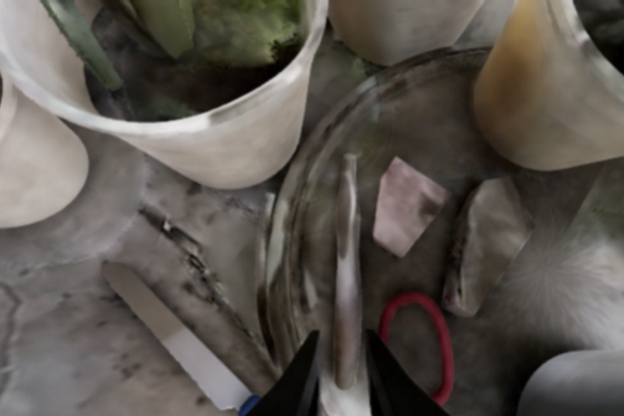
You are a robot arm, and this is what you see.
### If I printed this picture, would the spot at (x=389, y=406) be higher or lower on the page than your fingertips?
lower

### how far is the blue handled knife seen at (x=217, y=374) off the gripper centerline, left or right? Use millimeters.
60 millimeters left

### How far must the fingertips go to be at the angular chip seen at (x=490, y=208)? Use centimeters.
9.4 centimeters

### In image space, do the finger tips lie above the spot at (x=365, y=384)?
yep

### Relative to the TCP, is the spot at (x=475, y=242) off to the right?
yep

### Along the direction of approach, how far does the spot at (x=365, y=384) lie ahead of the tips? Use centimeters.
0.9 centimeters

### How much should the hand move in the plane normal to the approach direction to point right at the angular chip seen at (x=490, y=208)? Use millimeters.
72 millimeters right, 38 millimeters up

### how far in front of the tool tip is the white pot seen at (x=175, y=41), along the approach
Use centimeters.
5.5 centimeters

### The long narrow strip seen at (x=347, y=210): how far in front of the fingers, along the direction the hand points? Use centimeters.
4.9 centimeters

